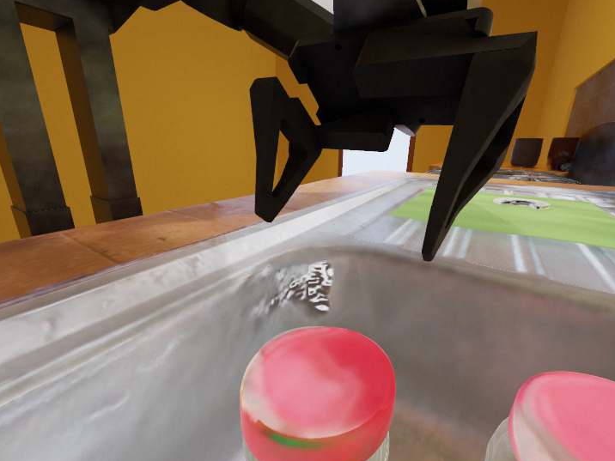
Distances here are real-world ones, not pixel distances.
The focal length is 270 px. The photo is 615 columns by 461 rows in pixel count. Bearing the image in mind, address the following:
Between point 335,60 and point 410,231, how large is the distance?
0.197 metres

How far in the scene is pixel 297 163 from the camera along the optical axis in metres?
0.184

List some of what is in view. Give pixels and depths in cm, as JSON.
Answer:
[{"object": "broken white ring", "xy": [536, 205], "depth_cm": 37.4}, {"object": "dark brown container", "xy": [520, 154], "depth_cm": 125.1}, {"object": "dark grey panel", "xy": [600, 166], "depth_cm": 71.5}]

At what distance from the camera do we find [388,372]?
124 mm

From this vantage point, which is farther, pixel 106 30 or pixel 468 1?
pixel 106 30

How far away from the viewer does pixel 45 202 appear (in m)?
0.373

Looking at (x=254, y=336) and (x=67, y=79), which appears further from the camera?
(x=67, y=79)

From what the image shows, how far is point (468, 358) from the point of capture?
0.215 m

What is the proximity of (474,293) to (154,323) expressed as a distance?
21.8 cm

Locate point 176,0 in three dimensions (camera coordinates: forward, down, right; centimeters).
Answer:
(38.1, -32.9, -18.6)

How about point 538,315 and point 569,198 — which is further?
point 569,198

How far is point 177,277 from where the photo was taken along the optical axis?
0.183 m

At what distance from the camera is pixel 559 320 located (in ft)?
0.583

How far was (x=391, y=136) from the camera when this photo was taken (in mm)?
174

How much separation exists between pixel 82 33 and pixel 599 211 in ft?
2.494

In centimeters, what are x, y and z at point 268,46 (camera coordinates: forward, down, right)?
(44.8, -31.0, -6.5)

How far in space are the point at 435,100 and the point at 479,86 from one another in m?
0.060

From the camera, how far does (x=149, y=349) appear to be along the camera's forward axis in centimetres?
14.6
